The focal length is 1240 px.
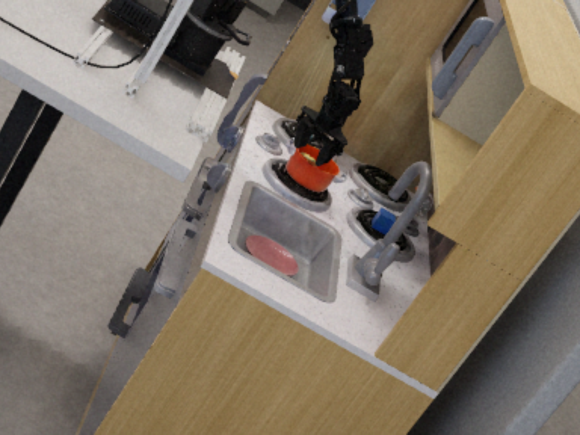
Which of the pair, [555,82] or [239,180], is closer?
[555,82]

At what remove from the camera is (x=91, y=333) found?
100.25 inches

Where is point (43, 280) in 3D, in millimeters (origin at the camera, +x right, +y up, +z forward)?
(-518, -131, 2607)

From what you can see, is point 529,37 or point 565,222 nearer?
point 565,222

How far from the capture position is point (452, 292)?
67.44 inches

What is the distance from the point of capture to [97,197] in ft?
9.924

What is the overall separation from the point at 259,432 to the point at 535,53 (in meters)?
0.680

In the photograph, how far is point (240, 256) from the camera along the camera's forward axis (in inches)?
70.62

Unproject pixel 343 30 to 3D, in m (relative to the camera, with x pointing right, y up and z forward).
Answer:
(0.083, 0.287, 1.911)

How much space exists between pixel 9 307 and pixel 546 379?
1.200m

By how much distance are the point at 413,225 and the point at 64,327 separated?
764 mm

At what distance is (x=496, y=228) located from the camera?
5.474 ft

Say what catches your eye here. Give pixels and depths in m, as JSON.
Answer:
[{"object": "microwave", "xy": [484, 18], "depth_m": 1.956}, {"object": "tap spout", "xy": [426, 180], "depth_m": 1.880}, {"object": "cabinet door", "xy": [136, 348], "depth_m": 1.970}]

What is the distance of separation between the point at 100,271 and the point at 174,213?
1.485 ft

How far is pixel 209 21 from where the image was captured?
2025 millimetres

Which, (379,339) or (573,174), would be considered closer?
(573,174)

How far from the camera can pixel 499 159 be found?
1.627 m

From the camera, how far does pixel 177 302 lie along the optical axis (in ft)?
5.857
